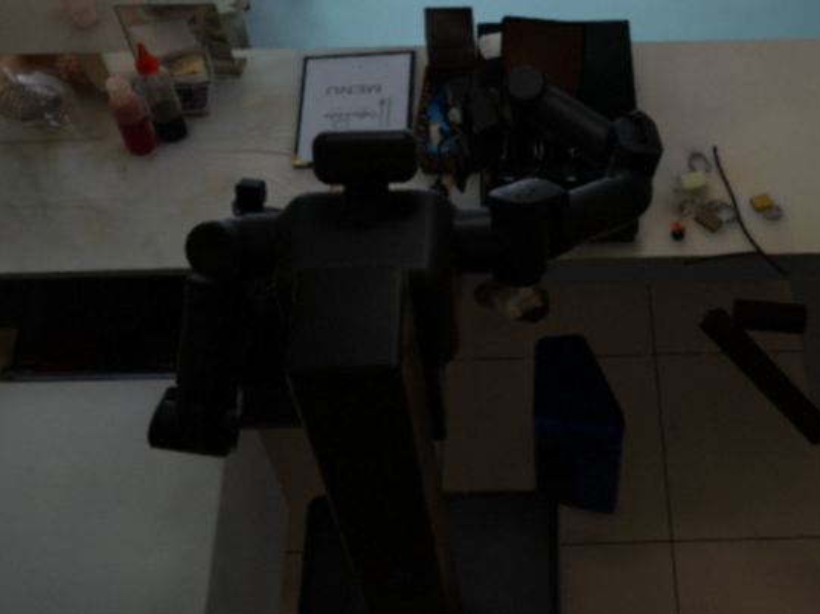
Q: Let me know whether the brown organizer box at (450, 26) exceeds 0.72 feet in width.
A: no
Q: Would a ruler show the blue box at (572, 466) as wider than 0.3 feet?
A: yes
